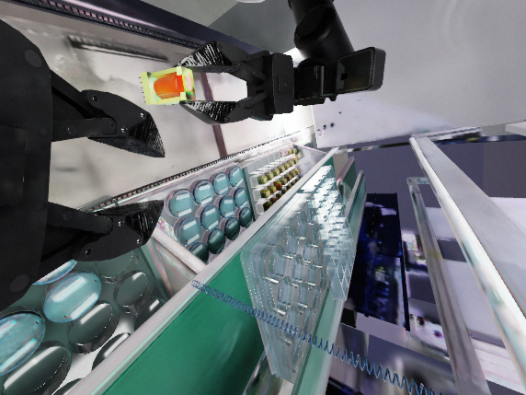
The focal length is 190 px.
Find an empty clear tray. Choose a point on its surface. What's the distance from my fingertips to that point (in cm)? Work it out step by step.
Where the fingertips would meet: at (160, 178), depth ≈ 19.2 cm
Empty clear tray: at (336, 269), depth ≈ 53.6 cm
Forward = object depth − fingertip depth = 53.6 − 19.2 = 34.4 cm
Right of the fingertips ≈ 34.8 cm
Down from the fingertips ≈ 26.0 cm
Distance = √(forward² + right² + down²) = √(34.4² + 34.8² + 26.0²) = 55.4 cm
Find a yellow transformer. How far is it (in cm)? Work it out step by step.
Location: (176, 91)
Edge pixels: (143, 90), (193, 82)
Apparent span = √((193 − 143)² + (90 − 82)²) = 51 px
Actual span ≈ 5.5 cm
Depth = focal length × actual span / apparent span = 190 × 5.5 / 51 = 20.5 cm
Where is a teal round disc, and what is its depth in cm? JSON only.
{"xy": [5, 345], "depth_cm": 21.8}
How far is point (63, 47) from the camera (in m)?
0.384
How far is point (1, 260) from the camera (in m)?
0.052
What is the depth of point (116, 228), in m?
0.113
